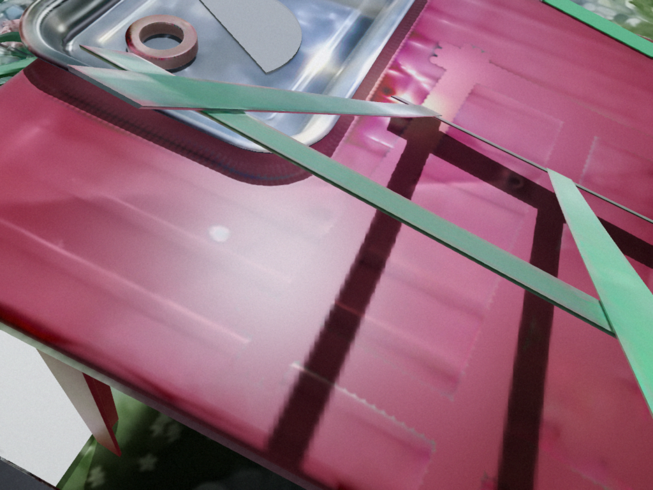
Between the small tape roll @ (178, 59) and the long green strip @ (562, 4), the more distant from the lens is the long green strip.
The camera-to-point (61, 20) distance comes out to 34.3cm.
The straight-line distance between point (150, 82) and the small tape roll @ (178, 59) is 26.0cm.
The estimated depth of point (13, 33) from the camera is 82.2cm.
